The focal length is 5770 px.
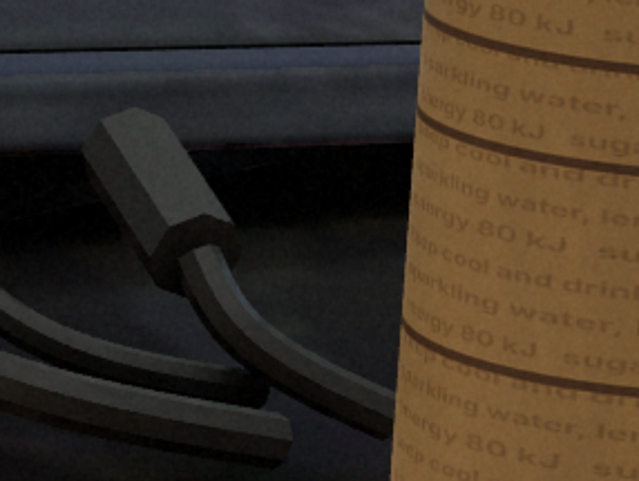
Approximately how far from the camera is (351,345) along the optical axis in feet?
2.437

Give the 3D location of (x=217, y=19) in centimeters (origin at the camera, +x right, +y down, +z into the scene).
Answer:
(-1.4, -3.0, 77.7)

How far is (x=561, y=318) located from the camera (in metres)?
0.580

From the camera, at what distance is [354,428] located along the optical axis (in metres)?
0.695

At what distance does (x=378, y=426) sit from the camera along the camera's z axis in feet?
2.275

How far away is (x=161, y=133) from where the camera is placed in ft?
2.322

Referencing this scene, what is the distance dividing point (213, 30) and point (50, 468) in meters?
0.100

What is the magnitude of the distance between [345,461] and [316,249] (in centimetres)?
7.4

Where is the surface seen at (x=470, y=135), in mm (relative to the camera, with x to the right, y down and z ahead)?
(15, -11, 584)

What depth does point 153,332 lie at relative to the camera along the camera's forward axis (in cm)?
73.8

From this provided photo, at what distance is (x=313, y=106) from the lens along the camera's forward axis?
2.519 ft

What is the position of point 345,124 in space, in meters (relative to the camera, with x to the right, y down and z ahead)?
(0.003, -0.016, 0.772)

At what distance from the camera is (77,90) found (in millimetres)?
745

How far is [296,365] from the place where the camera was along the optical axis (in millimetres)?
690
